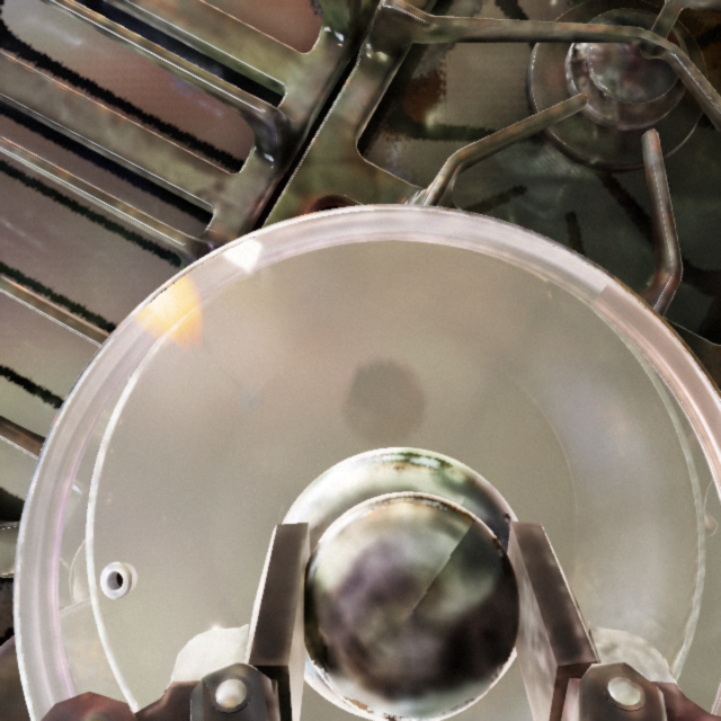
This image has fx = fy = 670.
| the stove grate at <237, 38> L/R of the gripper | left |
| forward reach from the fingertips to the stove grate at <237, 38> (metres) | 0.22 |
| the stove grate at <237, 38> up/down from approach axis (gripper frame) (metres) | up by 0.11 |
